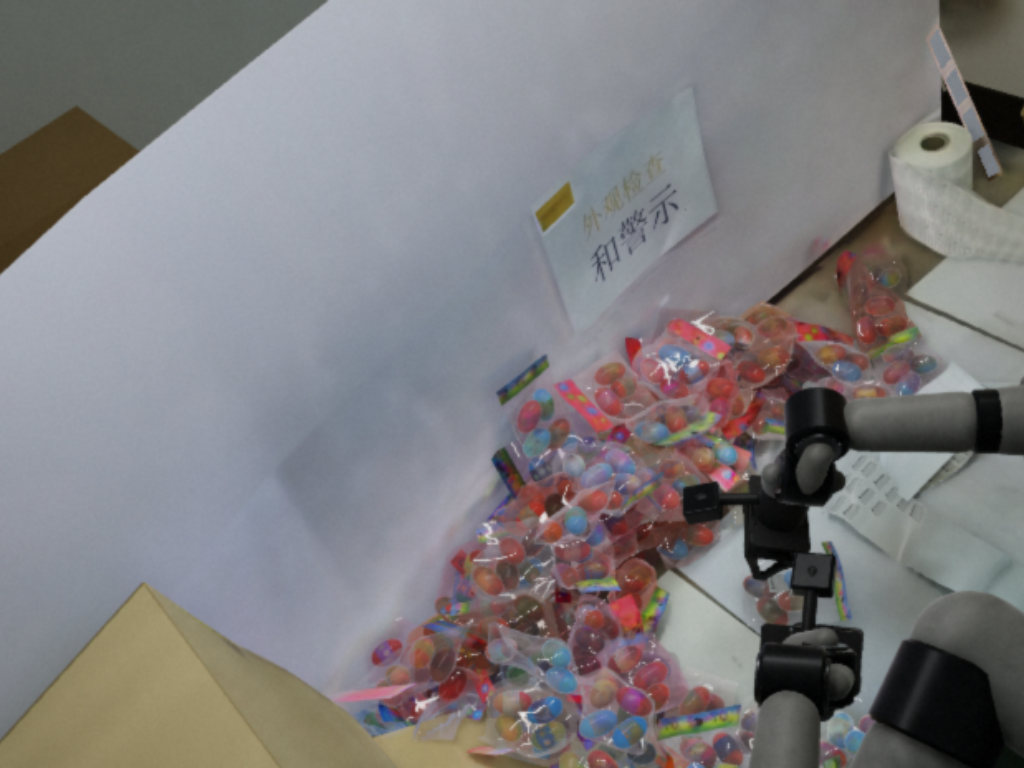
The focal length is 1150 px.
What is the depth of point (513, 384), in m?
1.441
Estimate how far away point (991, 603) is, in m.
0.776
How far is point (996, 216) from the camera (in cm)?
176.5
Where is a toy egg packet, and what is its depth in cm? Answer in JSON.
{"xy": [707, 753], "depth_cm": 128.7}
